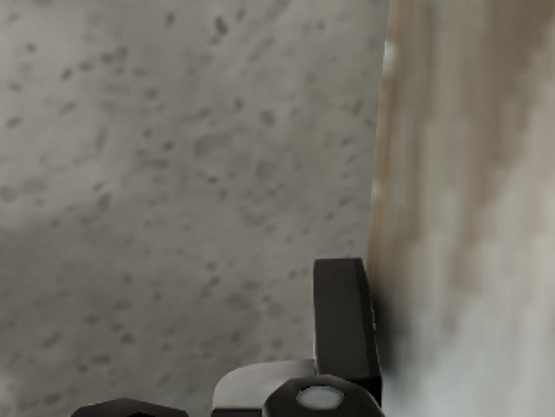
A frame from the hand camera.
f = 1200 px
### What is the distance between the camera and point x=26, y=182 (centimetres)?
approx. 19.2 centimeters

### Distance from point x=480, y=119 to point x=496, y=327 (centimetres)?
approx. 2.7 centimeters

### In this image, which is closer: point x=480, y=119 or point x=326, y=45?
point x=480, y=119

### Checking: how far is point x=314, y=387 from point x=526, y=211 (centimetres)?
approx. 3.2 centimeters

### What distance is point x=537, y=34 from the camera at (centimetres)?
approx. 12.7 centimeters

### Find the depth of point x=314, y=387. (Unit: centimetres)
approx. 12.7 centimeters

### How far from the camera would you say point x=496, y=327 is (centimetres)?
approx. 14.4 centimeters

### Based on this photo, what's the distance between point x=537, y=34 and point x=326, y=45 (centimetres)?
approx. 7.6 centimeters

